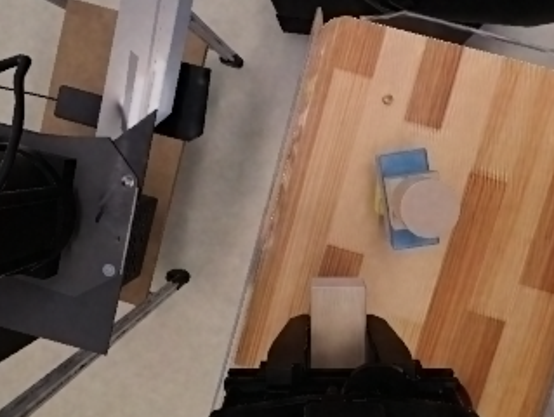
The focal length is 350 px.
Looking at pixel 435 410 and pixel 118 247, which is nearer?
pixel 435 410

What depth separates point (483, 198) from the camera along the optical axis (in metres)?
0.251

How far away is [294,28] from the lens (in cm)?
73.9

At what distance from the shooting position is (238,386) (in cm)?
15.9

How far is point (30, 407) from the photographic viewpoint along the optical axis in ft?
1.572

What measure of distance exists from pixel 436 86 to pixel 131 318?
24.78 inches

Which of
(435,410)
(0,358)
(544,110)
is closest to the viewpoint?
(435,410)

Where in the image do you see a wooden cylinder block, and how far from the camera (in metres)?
(435, 214), 0.163 metres

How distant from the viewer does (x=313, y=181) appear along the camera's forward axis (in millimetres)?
274

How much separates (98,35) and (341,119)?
24.45 inches

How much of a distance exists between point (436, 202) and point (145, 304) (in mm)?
681

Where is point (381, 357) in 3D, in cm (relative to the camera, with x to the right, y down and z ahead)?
(4.8, 6.3, 15.4)

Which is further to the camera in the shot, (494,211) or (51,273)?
(51,273)

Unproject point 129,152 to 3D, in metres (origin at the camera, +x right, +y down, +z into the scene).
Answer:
(-0.100, -0.044, 0.264)

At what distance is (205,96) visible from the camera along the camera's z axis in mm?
289

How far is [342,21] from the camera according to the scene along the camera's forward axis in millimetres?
250

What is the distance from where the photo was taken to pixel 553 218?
24.4 centimetres

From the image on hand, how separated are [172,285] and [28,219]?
61.0cm
